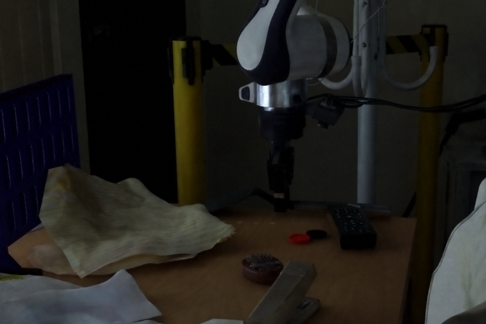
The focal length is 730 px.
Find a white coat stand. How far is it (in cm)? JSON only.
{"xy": [360, 61], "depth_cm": 131.2}
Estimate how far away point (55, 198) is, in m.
1.067
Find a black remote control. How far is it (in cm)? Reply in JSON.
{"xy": [345, 219], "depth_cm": 112.7}
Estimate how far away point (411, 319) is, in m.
2.268
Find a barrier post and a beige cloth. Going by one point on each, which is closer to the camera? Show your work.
Barrier post: pixel (192, 63), depth ≈ 157.5 cm
Beige cloth: pixel (126, 214), depth ≈ 113.8 cm
Depths: 113.8 < 157.5
Closer to the camera: beige cloth
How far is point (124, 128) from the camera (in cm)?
230.9
